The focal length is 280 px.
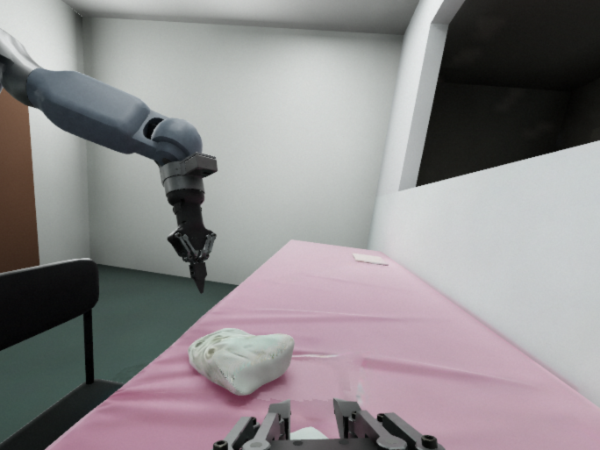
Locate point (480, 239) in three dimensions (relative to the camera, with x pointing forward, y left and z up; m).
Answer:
(0.978, -0.601, -0.067)

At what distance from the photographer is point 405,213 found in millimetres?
1914

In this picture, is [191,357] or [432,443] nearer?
[432,443]

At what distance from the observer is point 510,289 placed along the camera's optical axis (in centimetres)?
77.6

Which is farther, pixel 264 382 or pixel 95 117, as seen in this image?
pixel 95 117

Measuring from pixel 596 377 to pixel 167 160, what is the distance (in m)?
0.899

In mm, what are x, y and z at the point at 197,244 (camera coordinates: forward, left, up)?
(541, 207, -47)

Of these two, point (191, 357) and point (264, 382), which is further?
point (191, 357)

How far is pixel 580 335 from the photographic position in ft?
1.803

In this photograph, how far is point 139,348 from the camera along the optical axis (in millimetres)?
1683

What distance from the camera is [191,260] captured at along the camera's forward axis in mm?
527

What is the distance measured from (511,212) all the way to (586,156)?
0.741 ft

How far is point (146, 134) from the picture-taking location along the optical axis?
578mm

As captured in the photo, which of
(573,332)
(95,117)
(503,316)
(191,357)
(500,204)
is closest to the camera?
(191,357)

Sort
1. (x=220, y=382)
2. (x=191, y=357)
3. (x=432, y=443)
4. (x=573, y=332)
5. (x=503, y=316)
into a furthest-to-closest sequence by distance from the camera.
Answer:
(x=503, y=316)
(x=573, y=332)
(x=191, y=357)
(x=220, y=382)
(x=432, y=443)

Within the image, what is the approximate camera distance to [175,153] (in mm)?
546

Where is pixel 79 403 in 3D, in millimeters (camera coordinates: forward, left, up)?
(689, 630, -511)

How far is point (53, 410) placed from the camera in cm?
65.3

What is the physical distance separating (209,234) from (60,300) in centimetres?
45.8

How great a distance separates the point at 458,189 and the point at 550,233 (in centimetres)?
55.8

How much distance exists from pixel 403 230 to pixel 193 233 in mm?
1620

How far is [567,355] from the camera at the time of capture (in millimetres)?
563

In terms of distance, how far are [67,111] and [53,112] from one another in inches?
1.22
